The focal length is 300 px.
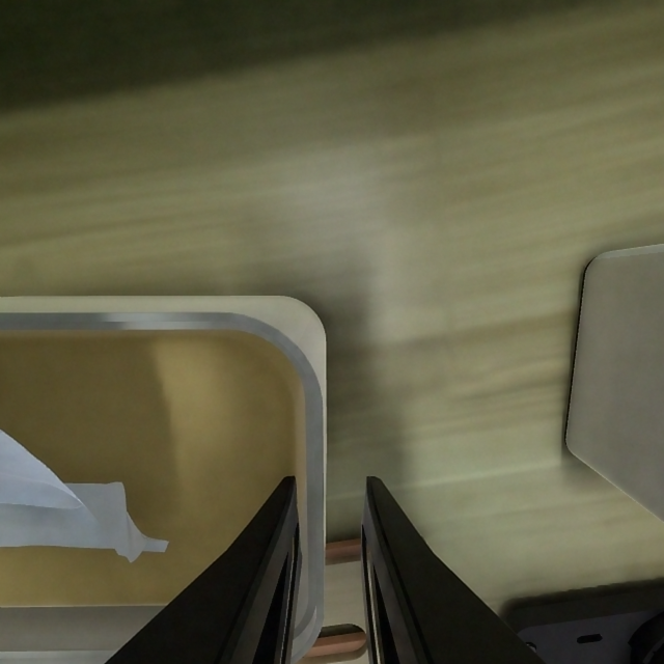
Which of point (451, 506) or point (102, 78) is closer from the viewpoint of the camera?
point (102, 78)

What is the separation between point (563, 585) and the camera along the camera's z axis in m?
0.19

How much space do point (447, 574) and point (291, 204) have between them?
0.500ft

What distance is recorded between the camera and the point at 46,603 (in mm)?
99

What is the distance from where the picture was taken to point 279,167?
14.9 centimetres

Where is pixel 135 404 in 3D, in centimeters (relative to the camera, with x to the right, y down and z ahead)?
(-5.7, 2.1, 8.7)

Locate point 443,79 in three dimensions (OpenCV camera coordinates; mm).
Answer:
(54, -122, 143)

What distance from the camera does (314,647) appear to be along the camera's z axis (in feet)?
0.62

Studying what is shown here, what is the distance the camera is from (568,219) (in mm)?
155

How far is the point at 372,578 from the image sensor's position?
0.249ft

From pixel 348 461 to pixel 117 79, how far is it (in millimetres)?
229

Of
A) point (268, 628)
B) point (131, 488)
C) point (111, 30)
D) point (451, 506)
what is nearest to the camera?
point (268, 628)

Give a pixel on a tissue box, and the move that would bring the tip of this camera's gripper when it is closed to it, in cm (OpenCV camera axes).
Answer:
[275, 323], offset (-1.4, -5.2, -1.2)

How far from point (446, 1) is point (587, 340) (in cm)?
17.8

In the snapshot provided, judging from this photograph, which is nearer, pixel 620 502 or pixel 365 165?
pixel 365 165

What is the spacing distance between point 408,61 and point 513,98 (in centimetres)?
5.4

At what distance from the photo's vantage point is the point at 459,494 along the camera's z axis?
0.18m

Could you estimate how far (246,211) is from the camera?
0.15 meters
